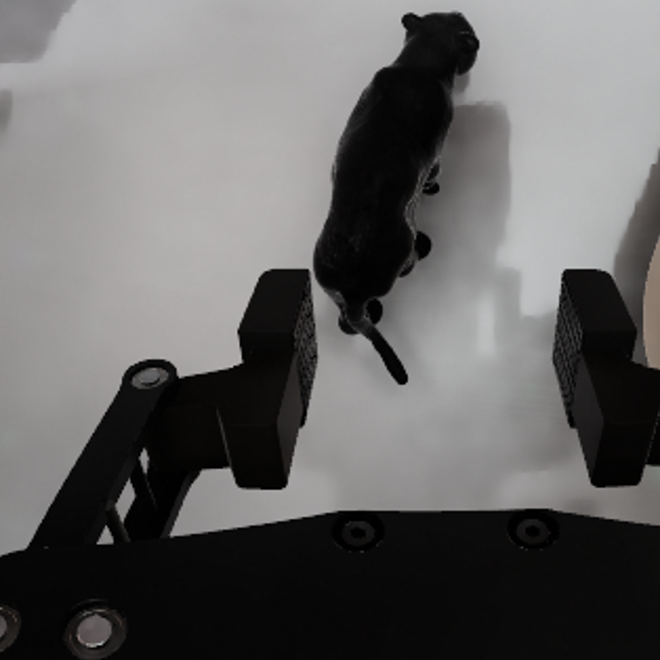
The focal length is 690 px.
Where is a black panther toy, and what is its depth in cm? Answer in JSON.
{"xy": [364, 196], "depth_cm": 16.3}
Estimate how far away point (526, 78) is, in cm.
22.2
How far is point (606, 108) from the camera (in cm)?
22.0
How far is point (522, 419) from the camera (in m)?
0.21
